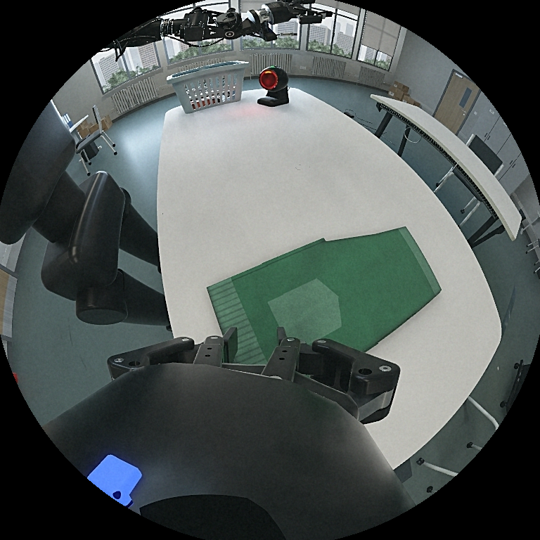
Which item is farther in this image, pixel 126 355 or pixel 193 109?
pixel 193 109

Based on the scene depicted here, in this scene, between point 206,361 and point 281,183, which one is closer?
point 206,361

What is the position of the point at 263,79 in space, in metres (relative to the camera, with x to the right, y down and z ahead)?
(-0.022, -0.620, 0.403)

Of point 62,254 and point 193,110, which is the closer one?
point 62,254

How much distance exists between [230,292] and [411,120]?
3.932ft

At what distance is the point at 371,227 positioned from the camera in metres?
0.271

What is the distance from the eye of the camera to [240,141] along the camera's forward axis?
1.199ft

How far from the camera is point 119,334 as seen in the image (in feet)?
2.889

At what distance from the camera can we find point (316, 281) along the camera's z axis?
0.226 metres

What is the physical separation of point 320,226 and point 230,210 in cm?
13.8

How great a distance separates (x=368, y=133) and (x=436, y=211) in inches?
12.44

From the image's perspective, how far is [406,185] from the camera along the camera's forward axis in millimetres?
324

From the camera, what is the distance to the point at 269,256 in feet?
0.815

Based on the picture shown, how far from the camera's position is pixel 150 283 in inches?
39.99

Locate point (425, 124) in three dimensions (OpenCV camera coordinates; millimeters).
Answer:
(879, -827, 594)

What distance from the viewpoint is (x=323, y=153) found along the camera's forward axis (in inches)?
13.73

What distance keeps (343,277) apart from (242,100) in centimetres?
71.9
